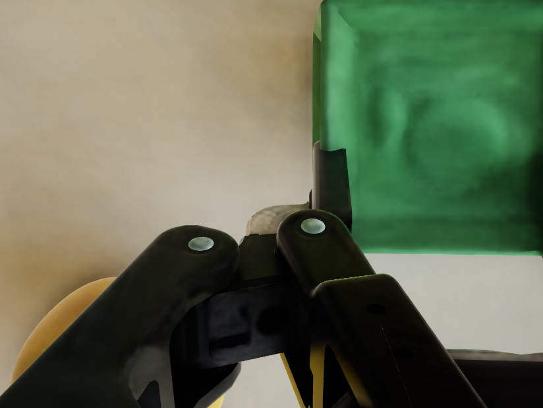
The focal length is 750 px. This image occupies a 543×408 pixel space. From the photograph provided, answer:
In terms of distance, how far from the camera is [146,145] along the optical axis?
233 millimetres

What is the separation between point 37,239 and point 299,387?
0.141 m

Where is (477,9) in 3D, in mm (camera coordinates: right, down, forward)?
(42, -40, 153)

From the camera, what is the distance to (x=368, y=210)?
0.163 meters

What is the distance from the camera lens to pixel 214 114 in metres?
0.230

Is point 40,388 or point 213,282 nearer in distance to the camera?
point 40,388

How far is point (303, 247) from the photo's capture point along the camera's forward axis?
0.119 meters

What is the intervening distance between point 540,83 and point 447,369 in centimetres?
9.2

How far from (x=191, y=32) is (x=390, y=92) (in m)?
0.088

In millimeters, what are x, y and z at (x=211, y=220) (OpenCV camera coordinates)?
(-19, 5, 236)

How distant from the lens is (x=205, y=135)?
0.759ft

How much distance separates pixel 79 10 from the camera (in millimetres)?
227

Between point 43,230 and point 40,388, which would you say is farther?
point 43,230

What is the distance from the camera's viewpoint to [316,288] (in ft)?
0.344

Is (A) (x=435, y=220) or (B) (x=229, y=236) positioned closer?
(B) (x=229, y=236)

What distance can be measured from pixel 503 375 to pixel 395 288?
1.8 cm

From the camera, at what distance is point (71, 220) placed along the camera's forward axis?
0.782ft

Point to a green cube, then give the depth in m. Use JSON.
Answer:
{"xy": [491, 90], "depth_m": 0.159}
